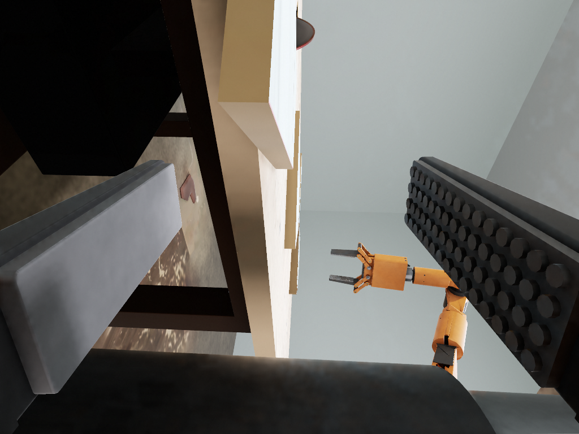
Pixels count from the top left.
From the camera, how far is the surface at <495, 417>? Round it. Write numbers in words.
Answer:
five inches
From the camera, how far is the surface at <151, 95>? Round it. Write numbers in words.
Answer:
twenty-eight inches
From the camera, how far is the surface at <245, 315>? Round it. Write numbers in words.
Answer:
twenty-seven inches
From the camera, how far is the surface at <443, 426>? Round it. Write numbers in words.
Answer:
four inches
